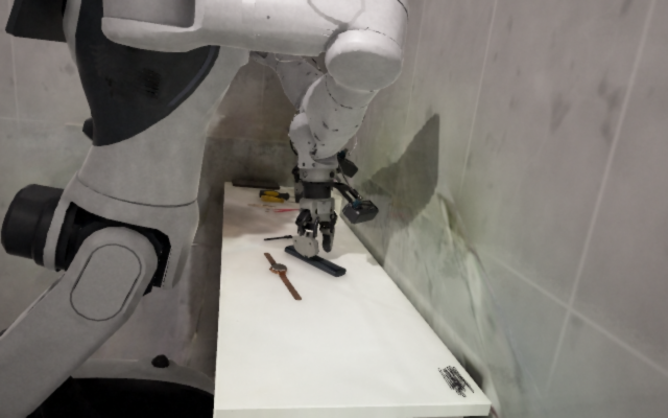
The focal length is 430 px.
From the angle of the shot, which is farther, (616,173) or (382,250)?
(382,250)

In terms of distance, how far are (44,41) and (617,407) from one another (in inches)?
63.86

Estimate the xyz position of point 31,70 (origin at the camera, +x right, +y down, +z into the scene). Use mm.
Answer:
(-929, -425, 1335)

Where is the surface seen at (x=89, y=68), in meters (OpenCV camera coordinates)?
(-0.396, -0.227, 0.702)

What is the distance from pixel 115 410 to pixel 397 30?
44.89 inches

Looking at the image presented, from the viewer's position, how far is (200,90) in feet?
2.408

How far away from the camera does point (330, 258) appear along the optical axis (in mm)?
953

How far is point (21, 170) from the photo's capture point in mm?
1404

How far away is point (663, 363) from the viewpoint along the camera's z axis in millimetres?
350

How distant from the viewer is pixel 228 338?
601mm

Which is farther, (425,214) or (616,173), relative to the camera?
(425,214)

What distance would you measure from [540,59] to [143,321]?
1591 millimetres

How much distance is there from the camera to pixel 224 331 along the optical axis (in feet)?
2.018

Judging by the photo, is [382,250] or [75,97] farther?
[75,97]

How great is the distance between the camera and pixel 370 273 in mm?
904

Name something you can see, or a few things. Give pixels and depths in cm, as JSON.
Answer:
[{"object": "long black bar", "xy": [339, 271], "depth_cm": 85.7}]

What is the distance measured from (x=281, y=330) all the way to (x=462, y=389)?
0.262 meters

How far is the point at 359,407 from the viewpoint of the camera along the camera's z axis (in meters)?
0.505
